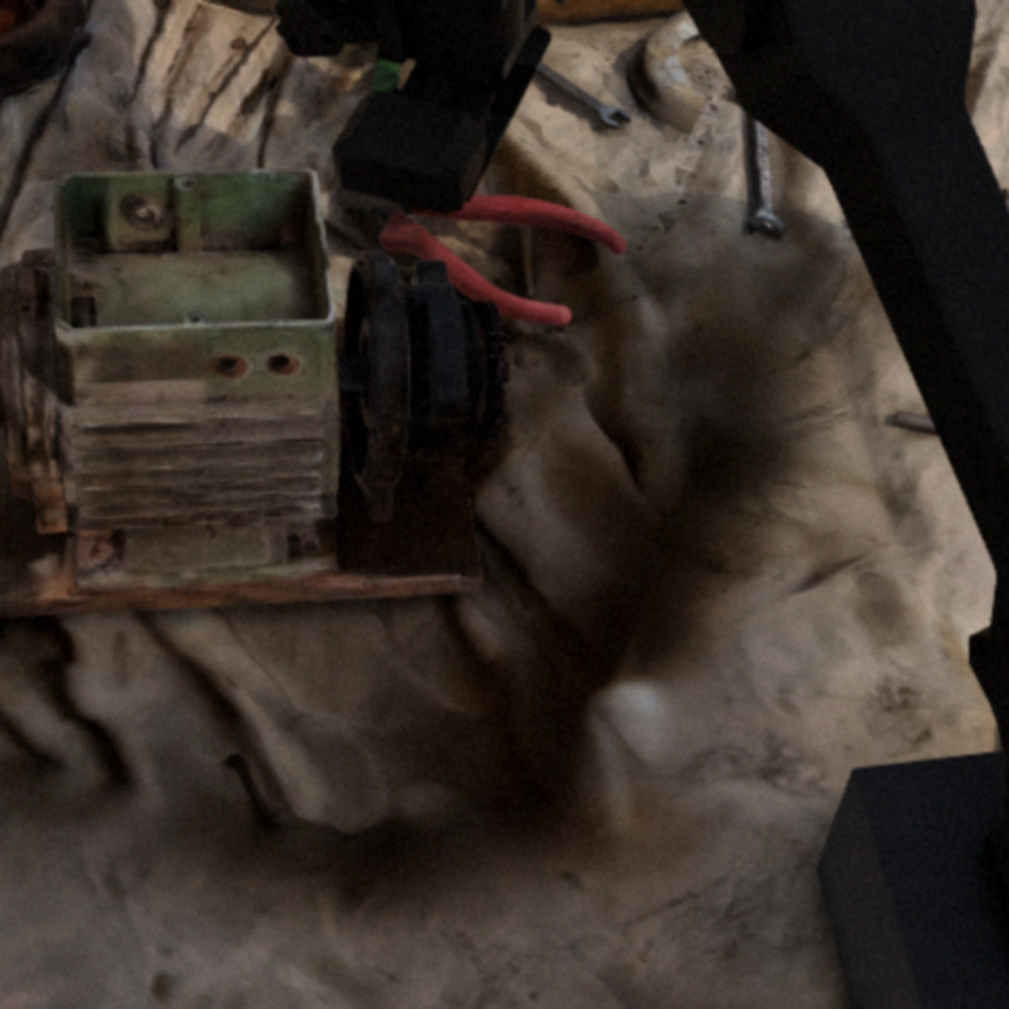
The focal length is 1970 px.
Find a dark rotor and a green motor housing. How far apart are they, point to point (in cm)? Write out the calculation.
Dark rotor: at (417, 368), depth ~ 84.2 cm
Green motor housing: at (196, 343), depth ~ 76.3 cm
Gap in the image plane ~ 7.8 cm
Depth gap = 84.2 - 76.3 = 7.9 cm
Total distance = sqrt(gap in the image plane**2 + depth gap**2) = sqrt(7.8**2 + 7.9**2) = 11.1 cm
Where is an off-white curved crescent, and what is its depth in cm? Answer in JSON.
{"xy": [654, 59], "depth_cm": 108.7}
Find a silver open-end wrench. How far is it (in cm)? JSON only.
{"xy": [776, 230], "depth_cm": 104.2}
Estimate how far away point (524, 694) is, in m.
0.846
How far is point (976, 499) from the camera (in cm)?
64.1
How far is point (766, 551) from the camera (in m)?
0.916
